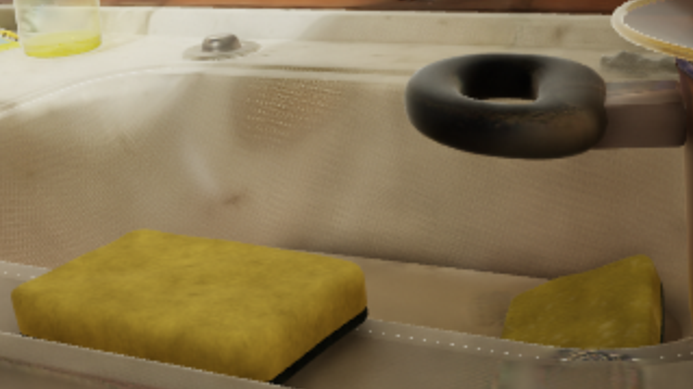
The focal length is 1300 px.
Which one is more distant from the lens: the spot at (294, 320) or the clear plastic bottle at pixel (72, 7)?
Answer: the clear plastic bottle at pixel (72, 7)
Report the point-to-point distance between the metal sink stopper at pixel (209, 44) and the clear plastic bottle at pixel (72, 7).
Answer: about 10.5 cm
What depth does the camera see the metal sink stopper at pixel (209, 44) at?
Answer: about 87.6 cm
